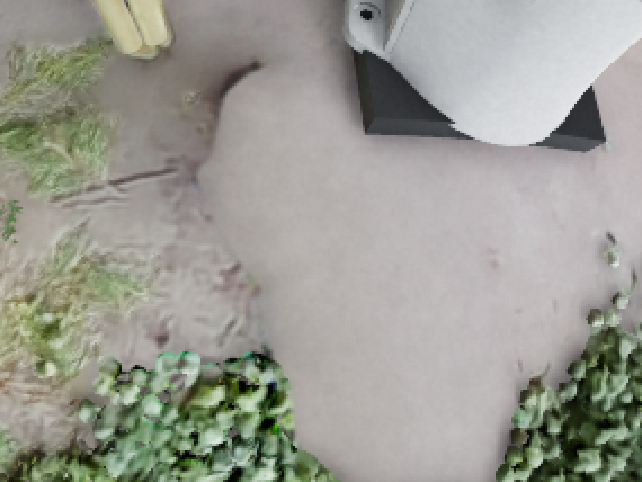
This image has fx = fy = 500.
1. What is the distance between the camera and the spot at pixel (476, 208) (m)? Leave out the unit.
0.311
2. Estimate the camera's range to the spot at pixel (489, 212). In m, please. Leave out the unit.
0.312
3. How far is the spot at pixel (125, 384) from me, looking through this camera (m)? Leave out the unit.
0.254
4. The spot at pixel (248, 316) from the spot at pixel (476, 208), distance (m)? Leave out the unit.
0.158
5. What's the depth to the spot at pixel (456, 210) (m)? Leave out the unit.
0.308
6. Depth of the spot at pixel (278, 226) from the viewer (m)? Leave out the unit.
0.287
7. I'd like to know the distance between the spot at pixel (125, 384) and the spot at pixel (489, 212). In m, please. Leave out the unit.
0.246
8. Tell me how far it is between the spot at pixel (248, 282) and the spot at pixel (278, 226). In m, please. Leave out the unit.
0.037
